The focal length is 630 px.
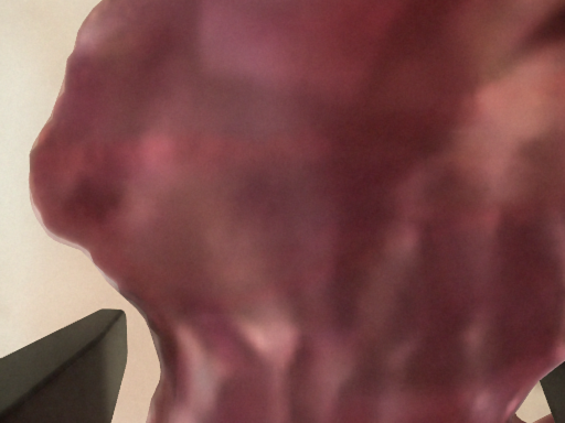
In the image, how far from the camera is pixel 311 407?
9.0cm

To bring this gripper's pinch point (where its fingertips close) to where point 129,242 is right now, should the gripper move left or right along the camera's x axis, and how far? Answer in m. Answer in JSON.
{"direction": "left", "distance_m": 0.030}

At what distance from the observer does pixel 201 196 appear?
0.090 meters

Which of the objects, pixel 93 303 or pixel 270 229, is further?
pixel 93 303

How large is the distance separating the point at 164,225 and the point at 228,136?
0.016 metres

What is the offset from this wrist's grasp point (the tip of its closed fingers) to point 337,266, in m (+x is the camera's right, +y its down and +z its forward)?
(0.000, -0.016, -0.020)

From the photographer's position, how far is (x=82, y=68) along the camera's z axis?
3.64 inches

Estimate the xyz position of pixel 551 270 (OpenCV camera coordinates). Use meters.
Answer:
(0.038, 0.008, 0.090)

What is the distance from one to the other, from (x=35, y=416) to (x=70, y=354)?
12 mm

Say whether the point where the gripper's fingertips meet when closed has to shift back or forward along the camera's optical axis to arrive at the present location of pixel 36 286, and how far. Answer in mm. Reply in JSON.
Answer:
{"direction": "forward", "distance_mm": 56}

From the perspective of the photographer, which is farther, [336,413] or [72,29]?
[72,29]

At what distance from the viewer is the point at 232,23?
0.288 ft

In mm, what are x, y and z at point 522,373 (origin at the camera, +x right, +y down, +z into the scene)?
(36, 24, 94)

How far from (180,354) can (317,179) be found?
0.111 ft

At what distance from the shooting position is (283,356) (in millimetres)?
90

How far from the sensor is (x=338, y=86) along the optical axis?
8.8cm

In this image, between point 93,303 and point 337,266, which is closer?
point 337,266

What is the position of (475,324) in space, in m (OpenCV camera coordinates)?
(0.028, 0.016, 0.090)

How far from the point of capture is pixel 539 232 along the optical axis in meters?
0.090

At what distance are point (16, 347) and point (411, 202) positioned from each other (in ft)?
0.404

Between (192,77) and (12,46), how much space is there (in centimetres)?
9.6

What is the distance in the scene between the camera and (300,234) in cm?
9.2

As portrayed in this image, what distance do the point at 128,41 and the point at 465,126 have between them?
0.162 feet

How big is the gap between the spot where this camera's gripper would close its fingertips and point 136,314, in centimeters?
7.4

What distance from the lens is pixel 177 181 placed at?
0.297 ft
